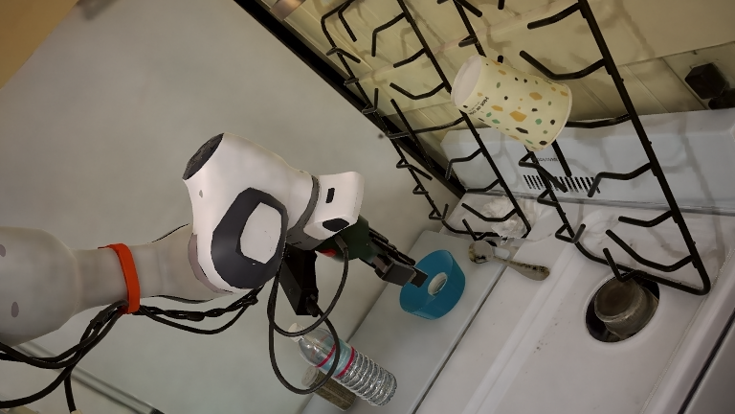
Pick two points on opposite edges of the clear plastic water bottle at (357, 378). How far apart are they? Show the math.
Physical span ≈ 5.6 cm
Edge pixels: (350, 390), (371, 359)
Span in the image = √((371 - 350)² + (390 - 359)²) = 37 px
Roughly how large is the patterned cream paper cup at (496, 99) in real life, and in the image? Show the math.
Physical span ≈ 13.0 cm
Edge pixels: (452, 84), (565, 123)
Span in the image = √((565 - 452)² + (123 - 84)²) = 120 px
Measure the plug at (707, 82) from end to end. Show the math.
Physical span ≈ 4.0 cm
Edge pixels: (693, 67), (720, 96)
Span in the image = √((720 - 693)² + (96 - 67)²) = 40 px
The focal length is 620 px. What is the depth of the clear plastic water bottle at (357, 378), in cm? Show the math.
Depth = focal length · physical span / span in the image = 620 · 5.6 / 37 = 93.8 cm
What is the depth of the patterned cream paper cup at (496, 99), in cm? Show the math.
Depth = focal length · physical span / span in the image = 620 · 13.0 / 120 = 67.2 cm
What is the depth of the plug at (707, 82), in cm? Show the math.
Depth = focal length · physical span / span in the image = 620 · 4.0 / 40 = 62.0 cm
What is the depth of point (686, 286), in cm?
69.3
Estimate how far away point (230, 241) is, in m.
0.649
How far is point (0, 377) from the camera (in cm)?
95.2
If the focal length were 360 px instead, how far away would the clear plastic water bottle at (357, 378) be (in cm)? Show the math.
Depth = focal length · physical span / span in the image = 360 · 5.6 / 37 = 54.5 cm
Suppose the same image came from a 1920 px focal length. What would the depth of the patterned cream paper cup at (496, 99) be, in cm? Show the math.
Depth = focal length · physical span / span in the image = 1920 · 13.0 / 120 = 208.0 cm
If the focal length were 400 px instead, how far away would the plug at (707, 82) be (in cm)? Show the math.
Depth = focal length · physical span / span in the image = 400 · 4.0 / 40 = 40.0 cm
